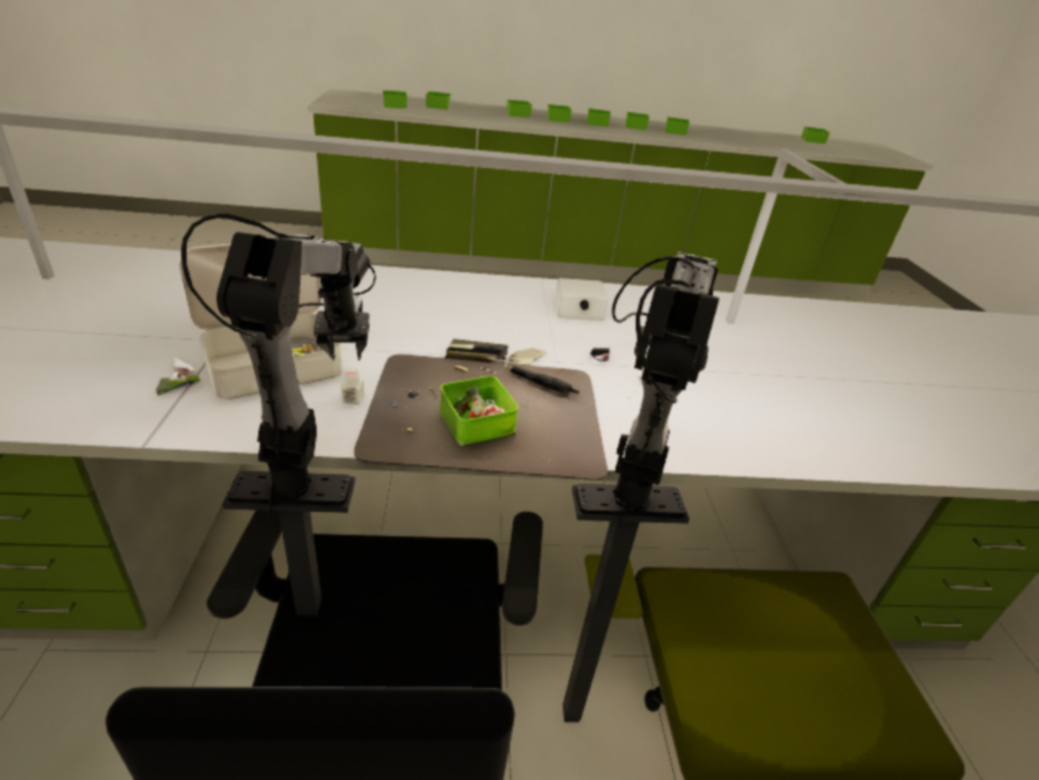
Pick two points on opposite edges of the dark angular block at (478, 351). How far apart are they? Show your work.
Physical span ≈ 15.1 cm
Edges: (446, 348), (505, 355)
Span in pixels = sqrt((505 - 446)^2 + (355 - 348)^2) = 59 px
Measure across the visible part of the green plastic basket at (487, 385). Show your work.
Physical span ≈ 16.1 cm
Edges: (442, 416), (516, 403)
Span in pixels = sqrt((516 - 442)^2 + (416 - 403)^2) = 75 px
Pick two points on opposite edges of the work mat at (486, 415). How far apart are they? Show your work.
Physical span ≈ 50.9 cm
Edges: (369, 406), (599, 425)
Span in pixels = sqrt((599 - 369)^2 + (425 - 406)^2) = 231 px
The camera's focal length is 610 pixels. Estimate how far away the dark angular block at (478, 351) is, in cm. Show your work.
Depth = focal length * physical span / span in pixels = 610 * 15.1 / 59 = 156.1 cm
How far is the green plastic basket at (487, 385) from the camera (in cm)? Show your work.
Depth = focal length * physical span / span in pixels = 610 * 16.1 / 75 = 130.9 cm
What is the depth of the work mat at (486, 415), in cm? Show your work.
Depth = focal length * physical span / span in pixels = 610 * 50.9 / 231 = 134.4 cm
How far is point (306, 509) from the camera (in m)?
1.061
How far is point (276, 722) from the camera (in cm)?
58.8
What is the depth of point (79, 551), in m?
1.398
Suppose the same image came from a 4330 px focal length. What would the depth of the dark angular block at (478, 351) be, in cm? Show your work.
Depth = focal length * physical span / span in pixels = 4330 * 15.1 / 59 = 1108.2 cm
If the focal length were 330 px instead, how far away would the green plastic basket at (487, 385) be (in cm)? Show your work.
Depth = focal length * physical span / span in pixels = 330 * 16.1 / 75 = 70.8 cm
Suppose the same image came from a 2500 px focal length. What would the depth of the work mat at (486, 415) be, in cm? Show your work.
Depth = focal length * physical span / span in pixels = 2500 * 50.9 / 231 = 550.9 cm
